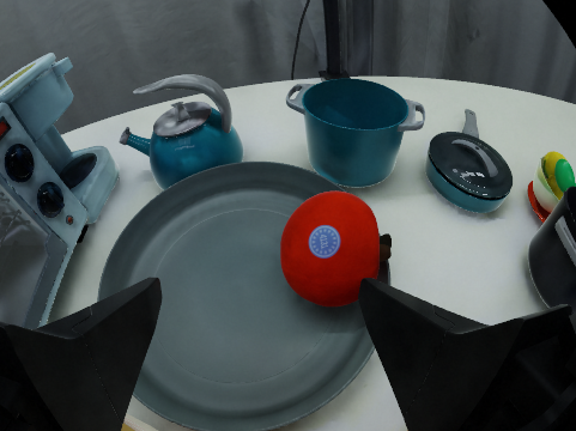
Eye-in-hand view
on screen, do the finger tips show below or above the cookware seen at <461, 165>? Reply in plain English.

The finger tips appear below the cookware seen at <461, 165> in the image.

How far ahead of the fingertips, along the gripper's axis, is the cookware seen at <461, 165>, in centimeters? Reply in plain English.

Still 15.5 centimetres.

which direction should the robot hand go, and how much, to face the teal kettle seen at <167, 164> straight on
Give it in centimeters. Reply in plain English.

Move 9.5 centimetres left and 3.2 centimetres up.

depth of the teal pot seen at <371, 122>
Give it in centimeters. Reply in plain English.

The depth is 32.5 centimetres.

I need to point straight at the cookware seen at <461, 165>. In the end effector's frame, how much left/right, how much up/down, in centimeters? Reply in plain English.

The in-plane displacement from the gripper axis to the cookware seen at <461, 165> amounts to 22.2 centimetres right and 4.6 centimetres up.

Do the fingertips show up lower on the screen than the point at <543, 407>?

No.

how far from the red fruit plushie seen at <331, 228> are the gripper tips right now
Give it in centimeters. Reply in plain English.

The red fruit plushie seen at <331, 228> is 8.3 centimetres away.

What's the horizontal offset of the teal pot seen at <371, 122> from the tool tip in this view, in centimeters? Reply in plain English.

15.0 centimetres right, approximately.

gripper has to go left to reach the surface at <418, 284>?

no

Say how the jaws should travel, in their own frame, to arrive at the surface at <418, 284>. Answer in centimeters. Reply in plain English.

Using the gripper's own axes, the move from the fingertips to the surface at <418, 284> is 14.4 centimetres right, 5.9 centimetres down and 9.7 centimetres forward.

